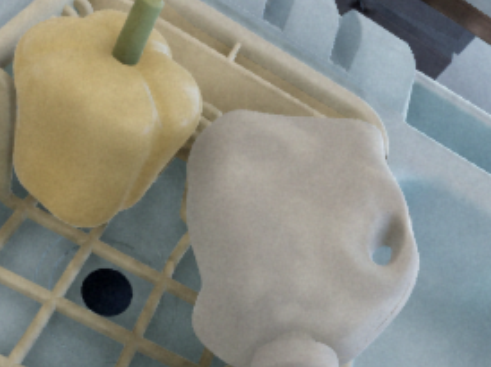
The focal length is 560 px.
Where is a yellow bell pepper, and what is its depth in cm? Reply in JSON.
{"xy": [110, 122], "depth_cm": 14.2}
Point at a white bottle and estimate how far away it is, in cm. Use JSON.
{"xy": [249, 224], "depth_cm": 13.6}
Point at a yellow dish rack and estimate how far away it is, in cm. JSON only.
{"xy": [244, 81], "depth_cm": 20.2}
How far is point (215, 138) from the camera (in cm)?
16.4
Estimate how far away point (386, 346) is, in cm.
23.6
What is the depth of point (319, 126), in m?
0.171
